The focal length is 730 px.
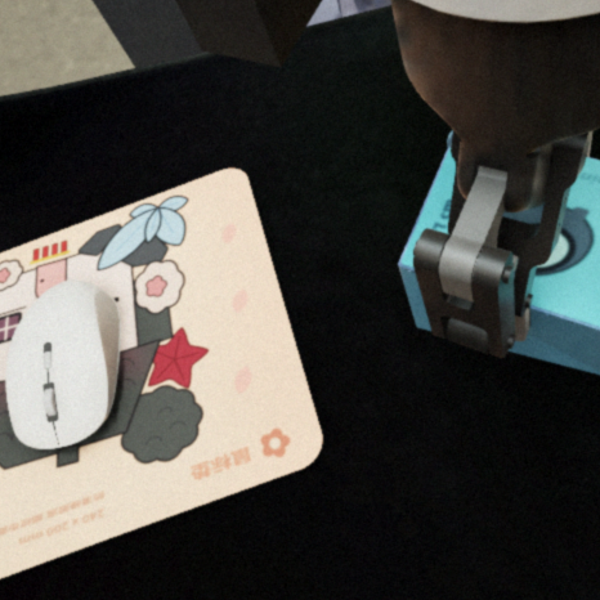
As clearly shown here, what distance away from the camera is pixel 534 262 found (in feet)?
0.742

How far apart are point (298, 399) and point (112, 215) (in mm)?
190

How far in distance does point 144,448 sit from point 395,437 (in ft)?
0.453

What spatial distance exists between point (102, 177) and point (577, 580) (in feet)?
1.259

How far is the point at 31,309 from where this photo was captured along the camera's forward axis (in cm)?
44.0

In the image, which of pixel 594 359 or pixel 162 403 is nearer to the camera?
pixel 594 359

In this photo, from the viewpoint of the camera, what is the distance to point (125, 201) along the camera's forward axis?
1.637 feet

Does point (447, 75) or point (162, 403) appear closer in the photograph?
point (447, 75)

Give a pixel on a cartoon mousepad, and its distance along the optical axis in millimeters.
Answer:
[184,443], 408 millimeters

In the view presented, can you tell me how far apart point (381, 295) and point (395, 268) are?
0.019m

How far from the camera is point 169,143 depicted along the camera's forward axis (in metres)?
0.513

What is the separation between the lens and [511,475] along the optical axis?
0.356 m

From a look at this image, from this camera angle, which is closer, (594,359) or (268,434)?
(594,359)

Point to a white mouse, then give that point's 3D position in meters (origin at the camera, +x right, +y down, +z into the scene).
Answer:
(57, 327), at (-0.137, 0.015, 0.425)

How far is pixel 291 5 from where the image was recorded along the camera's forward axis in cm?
17.9

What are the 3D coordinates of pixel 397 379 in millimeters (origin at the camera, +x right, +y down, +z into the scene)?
(52, 42, 393)

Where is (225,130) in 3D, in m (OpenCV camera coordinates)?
(-0.051, -0.118, 0.504)

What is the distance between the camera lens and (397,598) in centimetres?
34.8

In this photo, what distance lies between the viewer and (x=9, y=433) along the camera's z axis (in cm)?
44.0
